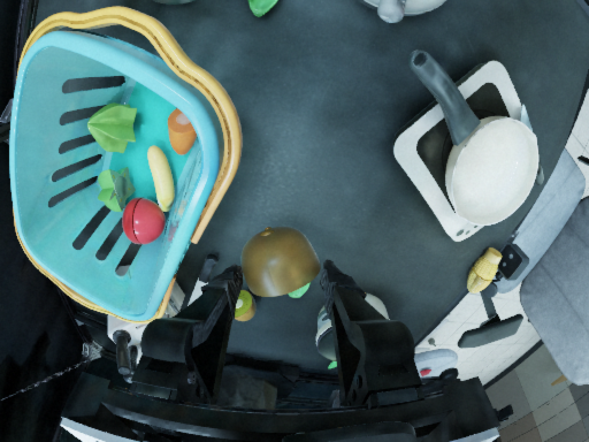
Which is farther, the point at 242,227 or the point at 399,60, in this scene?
the point at 242,227

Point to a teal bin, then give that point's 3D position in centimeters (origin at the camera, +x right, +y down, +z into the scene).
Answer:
[192, 196], at (-6.0, -1.4, 15.1)

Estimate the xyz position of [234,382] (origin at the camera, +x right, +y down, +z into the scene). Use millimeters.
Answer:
(-119, 318, 460)

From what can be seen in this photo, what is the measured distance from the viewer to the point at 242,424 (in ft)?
0.213

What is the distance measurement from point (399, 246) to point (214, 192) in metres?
0.263

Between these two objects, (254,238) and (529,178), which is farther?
(529,178)

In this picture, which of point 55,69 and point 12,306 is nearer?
point 55,69

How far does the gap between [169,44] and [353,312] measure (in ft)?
0.514

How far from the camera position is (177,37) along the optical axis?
20.4 centimetres

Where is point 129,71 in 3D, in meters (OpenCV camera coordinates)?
(-0.088, -0.079, 0.111)

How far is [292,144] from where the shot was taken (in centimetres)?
26.8

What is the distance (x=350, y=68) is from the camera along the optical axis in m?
0.224

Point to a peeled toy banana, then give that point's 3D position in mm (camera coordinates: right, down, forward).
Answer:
(160, 168), at (-140, -55, 258)

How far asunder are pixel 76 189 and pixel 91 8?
239 mm

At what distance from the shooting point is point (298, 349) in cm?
47.6

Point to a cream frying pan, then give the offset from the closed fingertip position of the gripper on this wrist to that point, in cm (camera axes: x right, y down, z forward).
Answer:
(483, 175), offset (21.0, -7.7, 7.8)

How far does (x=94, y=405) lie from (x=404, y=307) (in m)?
0.437

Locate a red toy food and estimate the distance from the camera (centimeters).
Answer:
(144, 233), 26.5 centimeters

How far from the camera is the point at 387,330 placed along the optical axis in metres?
0.086

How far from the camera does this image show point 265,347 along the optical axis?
0.473 meters

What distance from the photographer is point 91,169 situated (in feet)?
0.827
